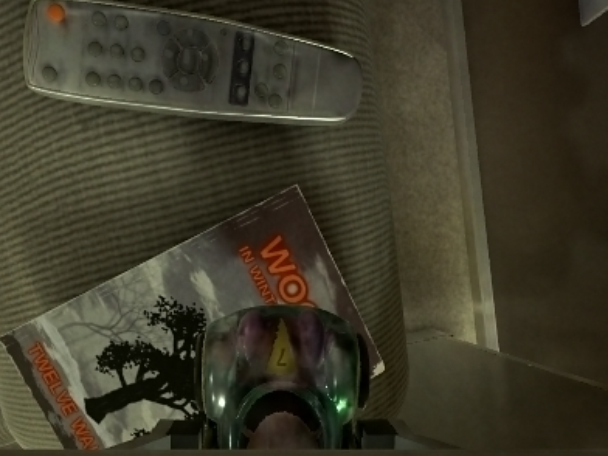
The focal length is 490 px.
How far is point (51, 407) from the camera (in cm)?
25.6
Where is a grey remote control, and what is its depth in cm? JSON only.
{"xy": [67, 38], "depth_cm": 23.7}
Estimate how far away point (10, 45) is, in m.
0.27
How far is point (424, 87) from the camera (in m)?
0.96
